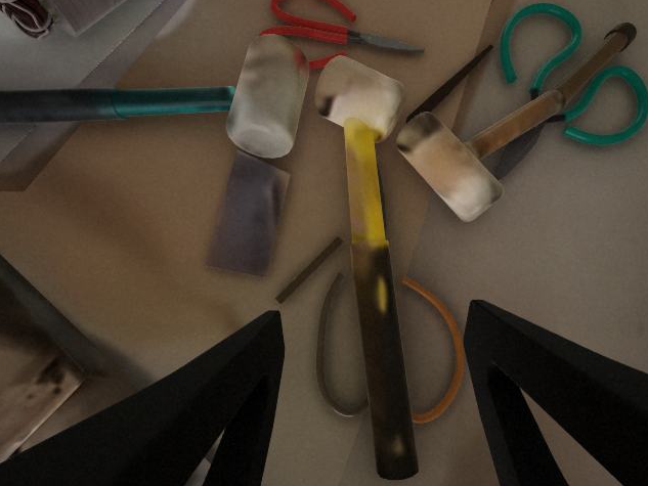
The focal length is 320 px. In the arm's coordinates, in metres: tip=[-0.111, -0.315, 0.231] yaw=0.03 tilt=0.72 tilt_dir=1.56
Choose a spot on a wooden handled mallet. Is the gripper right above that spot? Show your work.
Wooden handled mallet: pixel (477, 187)
Where the gripper would land: (356, 329)
Offset right in the picture ≈ 0.084 m
Offset up in the picture ≈ 0.096 m
Picture right, in the arm's axes = (cos(yaw), sin(yaw)) = (cos(0.03), sin(0.03)) = (1.000, 0.030)
Picture up, in the arm's axes = (-sin(yaw), cos(yaw)) = (-0.030, 1.000)
Move = offset right × picture right + offset up × picture up = 0.084 × (1.000, 0.030) + 0.096 × (-0.030, 1.000) = (0.081, 0.099) m
Goal = tip + move = (-0.111, -0.315) + (0.081, 0.099) = (-0.030, -0.216) m
Length of the move = √(0.081² + 0.099²) = 0.128 m
Lined up (within 0.02 m)? 0.128 ≥ 0.02, so no
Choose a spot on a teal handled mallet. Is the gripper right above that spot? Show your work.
Teal handled mallet: pixel (284, 72)
Where the gripper would land: (356, 329)
Offset right in the picture ≈ -0.055 m
Offset up in the picture ≈ 0.180 m
Picture right, in the arm's axes = (cos(yaw), sin(yaw)) = (cos(0.03), sin(0.03)) = (1.000, 0.030)
Picture up, in the arm's axes = (-sin(yaw), cos(yaw)) = (-0.030, 1.000)
Move = offset right × picture right + offset up × picture up = -0.055 × (1.000, 0.030) + 0.180 × (-0.030, 1.000) = (-0.060, 0.178) m
Goal = tip + move = (-0.111, -0.315) + (-0.060, 0.178) = (-0.171, -0.137) m
Length of the move = √((-0.060)² + 0.178²) = 0.188 m
Lined up (within 0.02 m)? 0.188 ≥ 0.02, so no
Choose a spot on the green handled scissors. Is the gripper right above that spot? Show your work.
Green handled scissors: pixel (514, 151)
Where the gripper would land: (356, 329)
Offset right in the picture ≈ 0.132 m
Offset up in the picture ≈ 0.143 m
Picture right, in the arm's axes = (cos(yaw), sin(yaw)) = (cos(0.03), sin(0.03)) = (1.000, 0.030)
Picture up, in the arm's axes = (-sin(yaw), cos(yaw)) = (-0.030, 1.000)
Move = offset right × picture right + offset up × picture up = 0.132 × (1.000, 0.030) + 0.143 × (-0.030, 1.000) = (0.128, 0.147) m
Goal = tip + move = (-0.111, -0.315) + (0.128, 0.147) = (0.017, -0.168) m
Length of the move = √(0.128² + 0.147²) = 0.195 m
Lined up (within 0.02 m)? 0.195 ≥ 0.02, so no
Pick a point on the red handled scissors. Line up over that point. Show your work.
Red handled scissors: pixel (297, 30)
Where the gripper would land: (356, 329)
Offset right in the picture ≈ -0.055 m
Offset up in the picture ≈ 0.265 m
Picture right, in the arm's axes = (cos(yaw), sin(yaw)) = (cos(0.03), sin(0.03)) = (1.000, 0.030)
Picture up, in the arm's axes = (-sin(yaw), cos(yaw)) = (-0.030, 1.000)
Move = offset right × picture right + offset up × picture up = -0.055 × (1.000, 0.030) + 0.265 × (-0.030, 1.000) = (-0.063, 0.263) m
Goal = tip + move = (-0.111, -0.315) + (-0.063, 0.263) = (-0.174, -0.052) m
Length of the move = √((-0.063)² + 0.263²) = 0.270 m
Lined up to begin with (within 0.02 m)? 0.270 ≥ 0.02, so no
